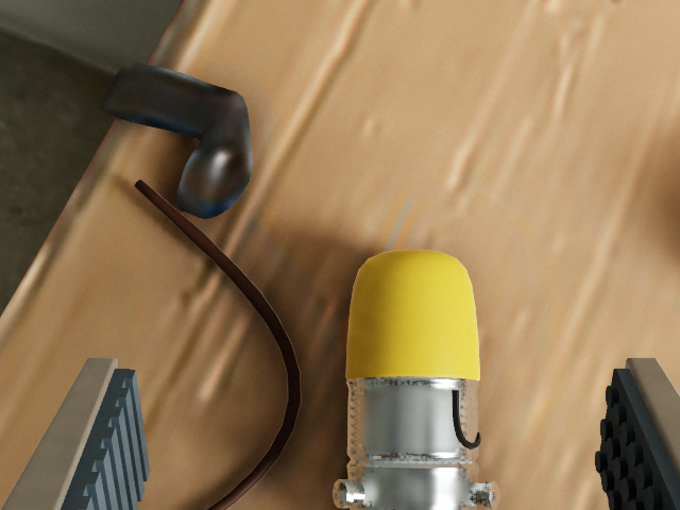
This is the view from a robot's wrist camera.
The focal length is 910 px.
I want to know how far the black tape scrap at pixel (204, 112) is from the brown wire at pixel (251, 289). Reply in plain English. The direct distance between the black tape scrap at pixel (204, 112) and the brown wire at pixel (251, 289) works out to 47 mm.
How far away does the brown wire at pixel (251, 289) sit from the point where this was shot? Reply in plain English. As far as I can tell, the brown wire at pixel (251, 289) is 219 mm from the camera.
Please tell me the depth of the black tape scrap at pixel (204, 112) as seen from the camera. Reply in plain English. From the lens, the black tape scrap at pixel (204, 112) is about 228 mm away.
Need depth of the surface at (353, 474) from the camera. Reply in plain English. In this image, the depth of the surface at (353, 474) is roughly 193 mm.
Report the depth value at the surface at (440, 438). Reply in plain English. From the lens, the surface at (440, 438) is about 187 mm away.
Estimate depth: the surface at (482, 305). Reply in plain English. From the lens, the surface at (482, 305) is about 222 mm away.
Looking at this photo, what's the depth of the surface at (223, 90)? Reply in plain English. In this image, the depth of the surface at (223, 90) is roughly 230 mm.
